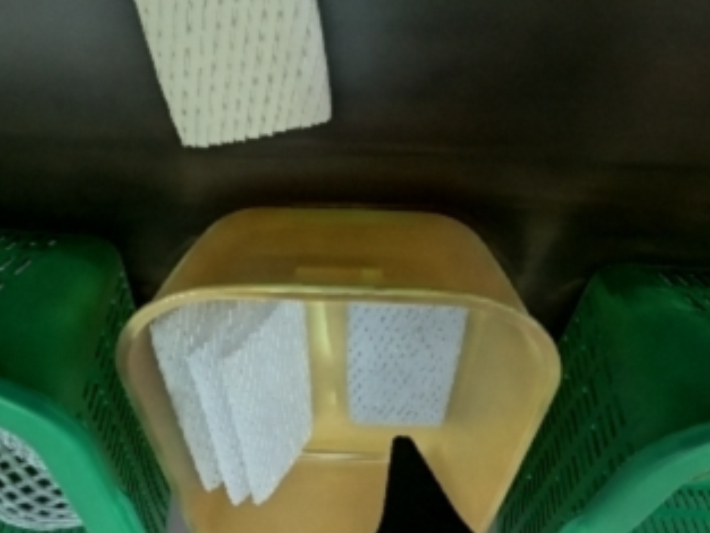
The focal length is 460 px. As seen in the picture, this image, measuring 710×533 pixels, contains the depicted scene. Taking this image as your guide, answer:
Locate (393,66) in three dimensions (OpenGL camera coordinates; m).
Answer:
(0.014, 0.074, -0.162)

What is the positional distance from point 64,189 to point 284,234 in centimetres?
10.6

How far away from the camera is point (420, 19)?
151mm

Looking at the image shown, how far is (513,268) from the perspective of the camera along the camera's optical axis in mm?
228

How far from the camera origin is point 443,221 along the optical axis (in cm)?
19.2

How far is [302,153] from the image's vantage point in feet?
0.61

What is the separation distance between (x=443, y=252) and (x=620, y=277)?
0.09m

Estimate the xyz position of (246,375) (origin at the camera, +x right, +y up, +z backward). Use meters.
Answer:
(-0.046, -0.044, -0.200)

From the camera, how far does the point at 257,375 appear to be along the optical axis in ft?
0.69

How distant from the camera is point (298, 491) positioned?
1.096ft

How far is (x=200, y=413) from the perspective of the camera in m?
0.22

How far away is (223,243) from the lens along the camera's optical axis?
0.17 metres

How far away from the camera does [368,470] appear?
343 mm

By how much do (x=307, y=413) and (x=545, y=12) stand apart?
0.24 meters

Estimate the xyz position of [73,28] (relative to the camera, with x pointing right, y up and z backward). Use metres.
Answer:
(-0.099, 0.085, -0.153)

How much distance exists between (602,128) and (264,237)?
13.7 cm

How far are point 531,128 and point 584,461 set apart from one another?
0.14 meters
